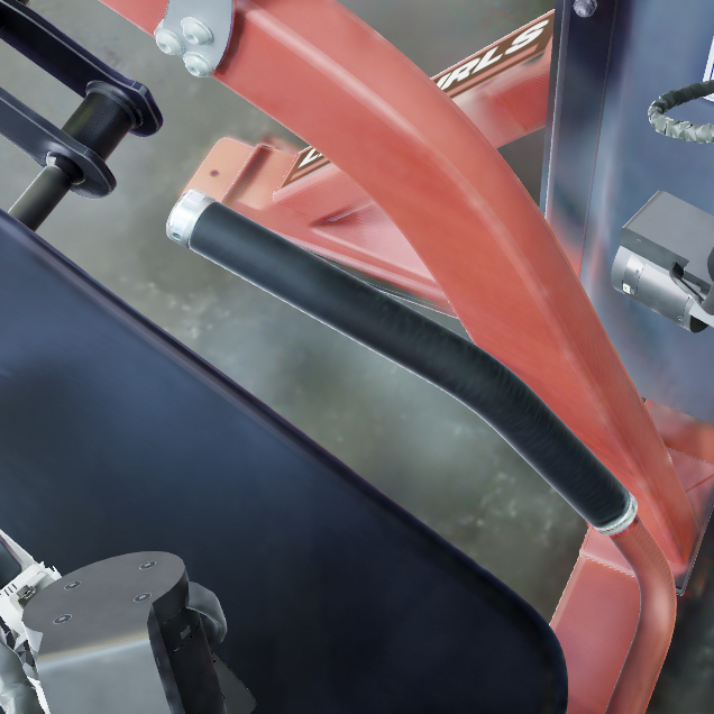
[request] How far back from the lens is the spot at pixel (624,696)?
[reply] 33.1 in
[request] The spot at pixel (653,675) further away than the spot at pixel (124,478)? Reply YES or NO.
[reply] YES
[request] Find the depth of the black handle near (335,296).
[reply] 29.7 in
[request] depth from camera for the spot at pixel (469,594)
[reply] 28.8 in
